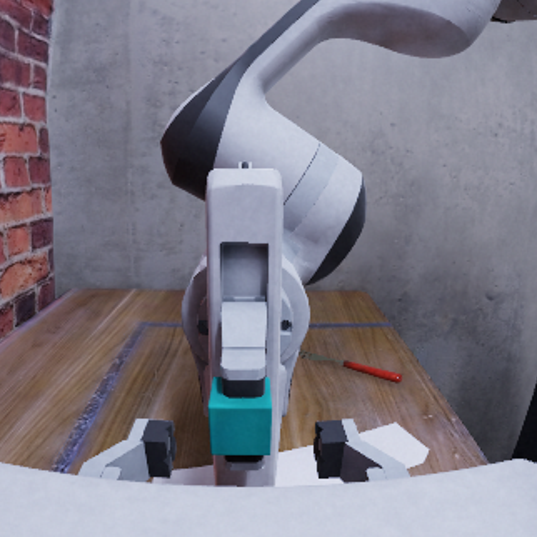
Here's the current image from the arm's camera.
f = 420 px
- How big is the sideways gap from the hand to pixel (264, 307), and which way (inches)? Tell me briefly.
- Maybe 0.3 inches to the right.
- Looking at the image, is pixel (357, 392) situated on the gripper's left or right? Tell me briefly.
- Right.
- Vertical misalignment, gripper frame, to pixel (264, 307): how much and which way (inches)? Tell me briefly.
- Move 1.5 inches up.
- At what distance from the camera does pixel (357, 392) appear (inches)? Tell me briefly.
- It's about 22.3 inches away.
